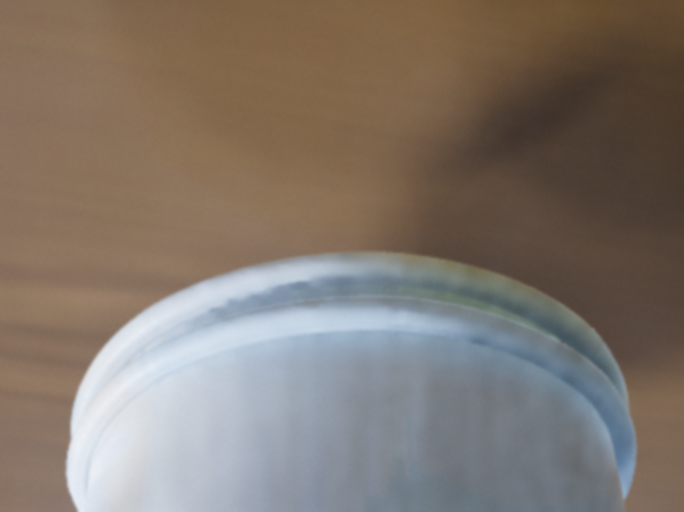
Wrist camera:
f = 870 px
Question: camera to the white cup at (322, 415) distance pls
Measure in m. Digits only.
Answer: 0.074

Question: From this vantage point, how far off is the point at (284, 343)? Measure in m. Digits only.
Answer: 0.080

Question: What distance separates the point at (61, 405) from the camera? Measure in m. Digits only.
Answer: 0.149

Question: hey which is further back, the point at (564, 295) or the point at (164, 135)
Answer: point at (564, 295)

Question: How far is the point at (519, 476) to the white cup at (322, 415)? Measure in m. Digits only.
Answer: 0.017

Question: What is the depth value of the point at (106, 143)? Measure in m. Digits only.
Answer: 0.111

